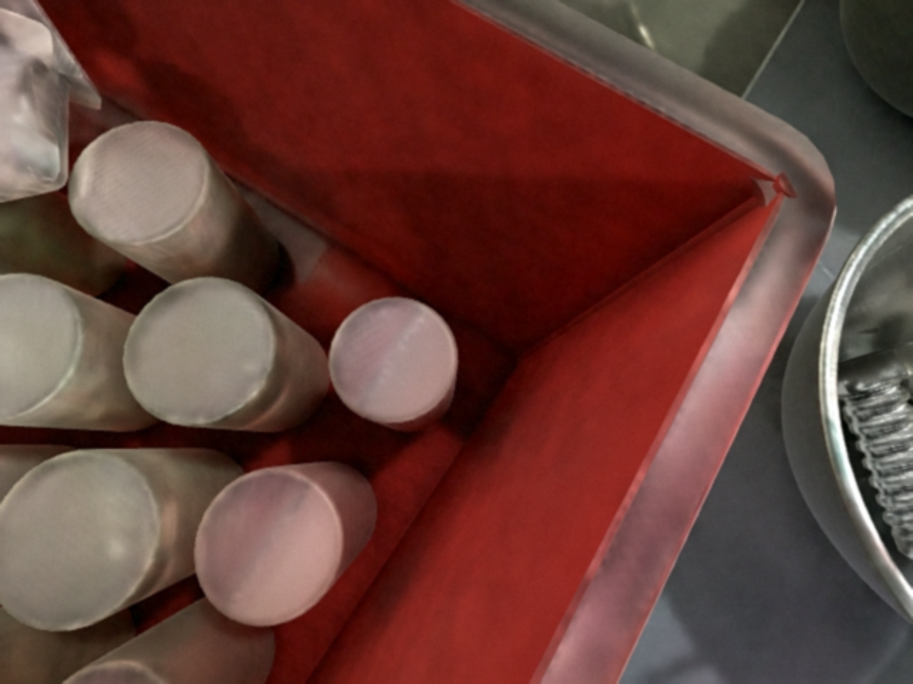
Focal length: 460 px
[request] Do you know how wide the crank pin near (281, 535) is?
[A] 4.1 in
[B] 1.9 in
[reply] B
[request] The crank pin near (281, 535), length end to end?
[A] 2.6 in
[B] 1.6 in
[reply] A
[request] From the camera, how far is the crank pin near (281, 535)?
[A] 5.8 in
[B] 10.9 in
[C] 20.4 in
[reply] A
